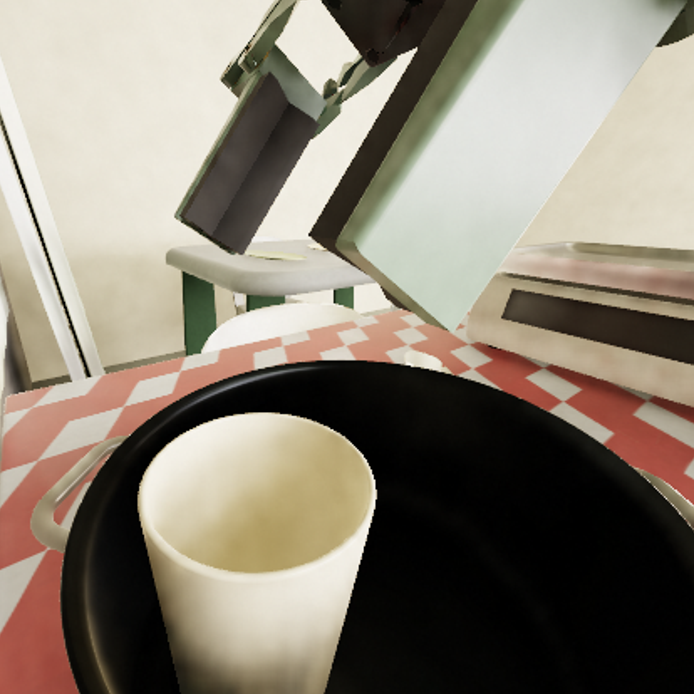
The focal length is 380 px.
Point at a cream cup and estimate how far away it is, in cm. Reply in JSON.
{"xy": [260, 639], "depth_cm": 8.7}
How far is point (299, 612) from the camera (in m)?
0.087
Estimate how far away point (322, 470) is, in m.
0.136
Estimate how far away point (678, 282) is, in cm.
31.9
